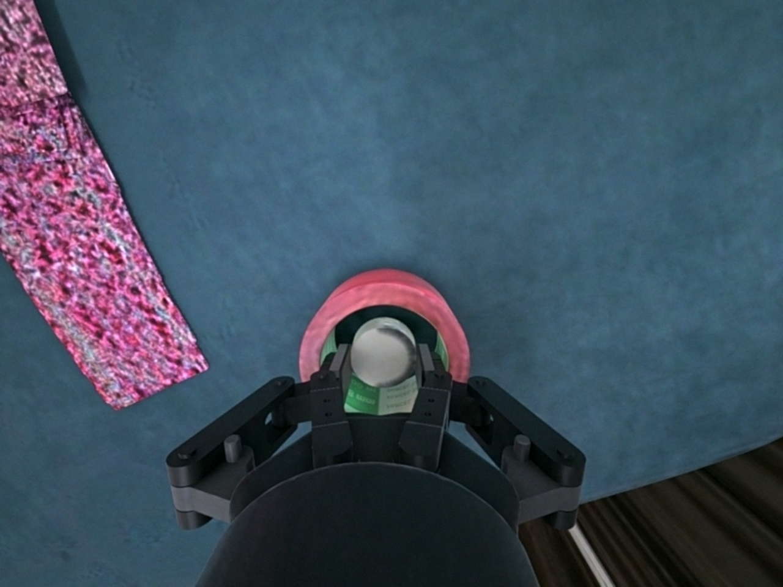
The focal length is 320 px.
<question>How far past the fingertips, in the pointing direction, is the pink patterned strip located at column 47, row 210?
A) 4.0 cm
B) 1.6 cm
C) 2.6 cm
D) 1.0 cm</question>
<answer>A)</answer>
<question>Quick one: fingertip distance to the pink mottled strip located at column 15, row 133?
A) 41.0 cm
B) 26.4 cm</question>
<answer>B)</answer>
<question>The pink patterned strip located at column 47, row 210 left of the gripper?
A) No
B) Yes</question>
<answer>B)</answer>
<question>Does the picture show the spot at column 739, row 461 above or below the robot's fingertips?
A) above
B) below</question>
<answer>B)</answer>
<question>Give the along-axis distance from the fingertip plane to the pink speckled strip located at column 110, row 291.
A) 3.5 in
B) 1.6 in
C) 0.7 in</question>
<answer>B)</answer>
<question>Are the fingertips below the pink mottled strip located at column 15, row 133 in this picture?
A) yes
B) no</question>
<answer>A)</answer>
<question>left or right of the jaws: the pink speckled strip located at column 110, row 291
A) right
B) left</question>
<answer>B)</answer>
